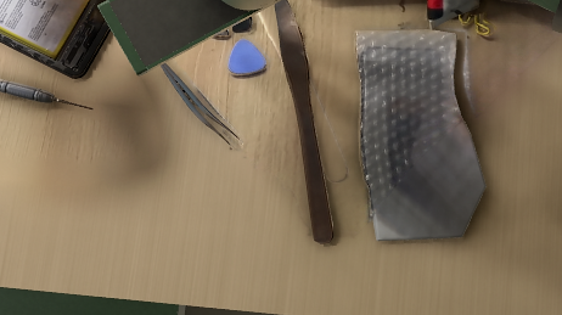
How wide is the bubble wrap packet, so I know how far to open the claw?
a: 13.9 cm
b: 6.5 cm
c: 9.5 cm
c: 9.5 cm
how big is the bubble wrap packet lengthwise
a: 8.7 cm
b: 18.0 cm
b: 18.0 cm
Work out how far the metal tweezers is from the camera's viewpoint.
a: 92.0 cm
b: 139.0 cm
c: 60.8 cm
d: 40.3 cm
c: 60.8 cm
